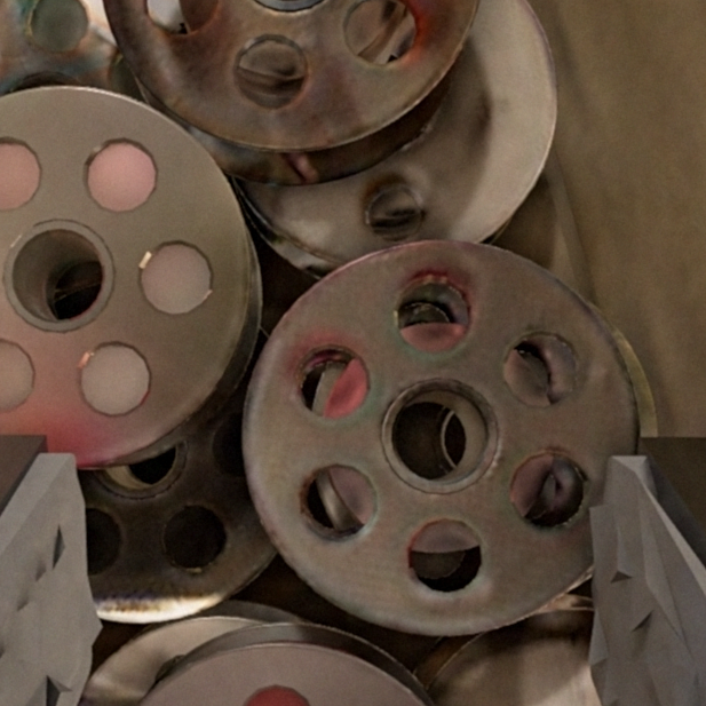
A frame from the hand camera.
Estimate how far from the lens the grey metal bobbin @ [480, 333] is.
7.7cm
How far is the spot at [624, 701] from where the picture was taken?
6.3cm
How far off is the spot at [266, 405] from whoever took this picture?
7.6cm
